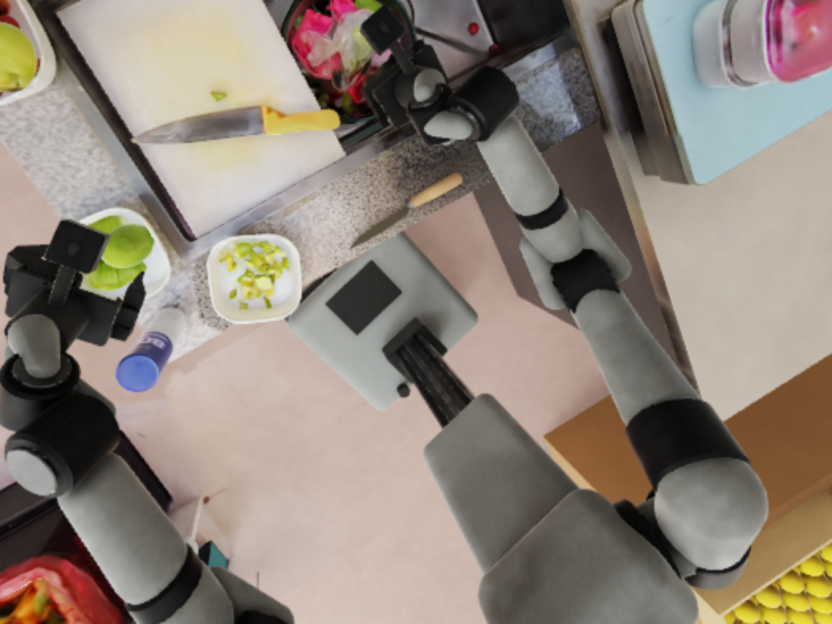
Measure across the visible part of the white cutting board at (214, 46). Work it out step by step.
Actual size ≈ 26.7 cm
Endpoints: (111, 103), (271, 16)
Apparent size = √((271 - 111)² + (103 - 16)²) = 182 px
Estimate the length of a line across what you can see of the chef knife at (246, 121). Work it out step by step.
Actual size ≈ 28.6 cm
Endpoints: (143, 131), (336, 113)
Apparent size = √((336 - 143)² + (131 - 113)²) = 194 px
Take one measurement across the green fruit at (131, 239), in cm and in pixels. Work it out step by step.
Actual size ≈ 6.4 cm
Endpoints: (122, 268), (137, 224)
Apparent size = √((137 - 122)² + (268 - 224)²) = 46 px
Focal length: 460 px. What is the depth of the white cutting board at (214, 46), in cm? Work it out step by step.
Distance from the camera = focal length × actual size / apparent size = 460 × 26.7 / 182 = 67.5 cm
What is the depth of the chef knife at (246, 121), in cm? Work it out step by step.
Distance from the camera = focal length × actual size / apparent size = 460 × 28.6 / 194 = 67.8 cm
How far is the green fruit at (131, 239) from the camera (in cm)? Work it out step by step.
Distance from the camera = focal length × actual size / apparent size = 460 × 6.4 / 46 = 64.0 cm
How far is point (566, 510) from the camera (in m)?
0.534
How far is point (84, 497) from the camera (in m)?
0.366
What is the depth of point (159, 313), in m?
0.682
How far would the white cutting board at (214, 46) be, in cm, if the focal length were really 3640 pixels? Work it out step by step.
Distance from the camera = focal length × actual size / apparent size = 3640 × 26.7 / 182 = 534.0 cm
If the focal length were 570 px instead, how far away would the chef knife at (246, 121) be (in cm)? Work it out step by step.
Distance from the camera = focal length × actual size / apparent size = 570 × 28.6 / 194 = 84.0 cm
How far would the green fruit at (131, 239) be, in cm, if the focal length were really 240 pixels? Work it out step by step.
Distance from the camera = focal length × actual size / apparent size = 240 × 6.4 / 46 = 33.4 cm
